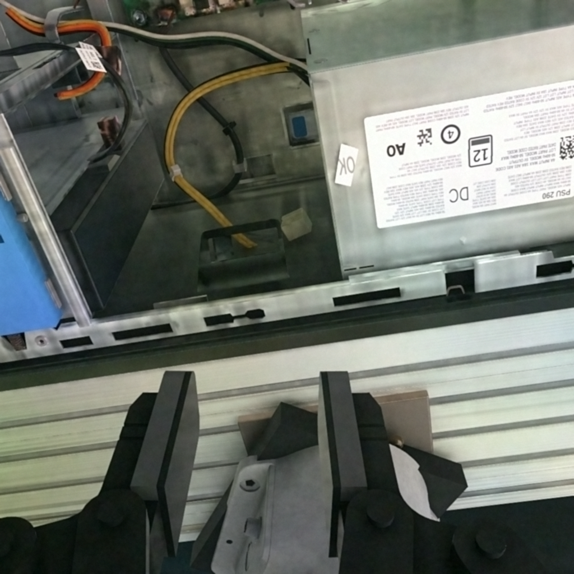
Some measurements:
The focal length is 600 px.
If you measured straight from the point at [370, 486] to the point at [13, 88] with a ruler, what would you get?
7.3 inches
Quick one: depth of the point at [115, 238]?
10.9 inches
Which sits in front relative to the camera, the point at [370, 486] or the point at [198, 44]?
the point at [370, 486]
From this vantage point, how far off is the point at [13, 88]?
8.4 inches
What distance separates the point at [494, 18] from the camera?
8.7 inches
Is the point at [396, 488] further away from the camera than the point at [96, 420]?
no
